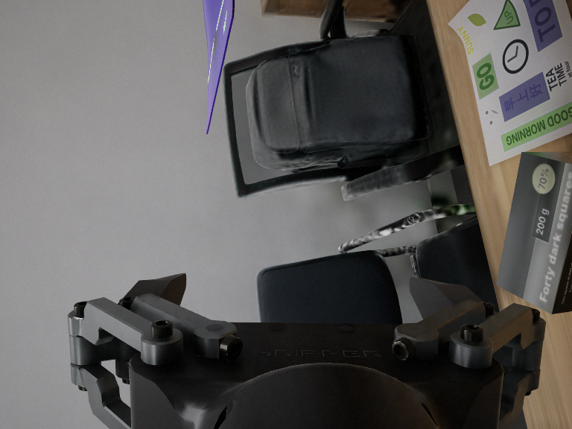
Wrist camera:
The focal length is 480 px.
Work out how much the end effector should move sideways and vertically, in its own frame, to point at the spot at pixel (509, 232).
Aligning the claw with the spot at pixel (509, 232) in the end effector's frame takes 20.6 cm to the right and 2.4 cm down.
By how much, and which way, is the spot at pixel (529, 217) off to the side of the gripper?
The left/right displacement of the spot at pixel (529, 217) relative to the tool tip is 21.3 cm to the right.
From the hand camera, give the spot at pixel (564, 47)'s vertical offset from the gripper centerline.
For the arm to point straight at the spot at pixel (564, 47), its up/down shift in the gripper's own frame is 14.9 cm up.
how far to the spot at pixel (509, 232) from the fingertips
The gap between the jaw tips and the spot at pixel (509, 232) is about 29.5 cm.
